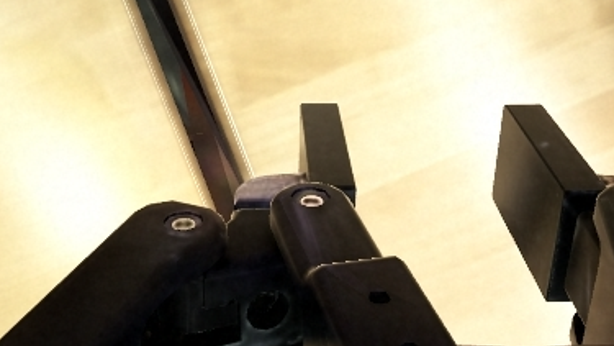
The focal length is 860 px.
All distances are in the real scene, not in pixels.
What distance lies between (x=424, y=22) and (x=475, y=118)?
0.05m

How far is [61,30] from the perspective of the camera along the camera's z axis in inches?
10.20

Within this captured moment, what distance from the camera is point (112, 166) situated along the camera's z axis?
28.5 cm

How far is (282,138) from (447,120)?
0.207 feet

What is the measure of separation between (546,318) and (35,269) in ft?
0.71

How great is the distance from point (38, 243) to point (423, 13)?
15.3 centimetres

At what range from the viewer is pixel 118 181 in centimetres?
28.8

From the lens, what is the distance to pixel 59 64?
26.4 centimetres

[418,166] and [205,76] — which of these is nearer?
[205,76]

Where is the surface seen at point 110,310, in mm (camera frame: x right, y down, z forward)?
(-23, 16, 100)

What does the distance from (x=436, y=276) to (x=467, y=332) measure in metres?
0.04

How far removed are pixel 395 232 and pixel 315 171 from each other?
19.9 centimetres

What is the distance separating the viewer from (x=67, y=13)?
0.845 ft

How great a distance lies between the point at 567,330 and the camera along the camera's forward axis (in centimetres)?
38.8

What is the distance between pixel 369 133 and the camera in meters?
0.31

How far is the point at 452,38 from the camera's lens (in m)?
0.30

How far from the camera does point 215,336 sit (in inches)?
4.95

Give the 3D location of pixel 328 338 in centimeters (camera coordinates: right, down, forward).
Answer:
(0.2, 1.8, 9.6)

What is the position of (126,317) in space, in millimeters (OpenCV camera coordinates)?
(-21, 17, 100)
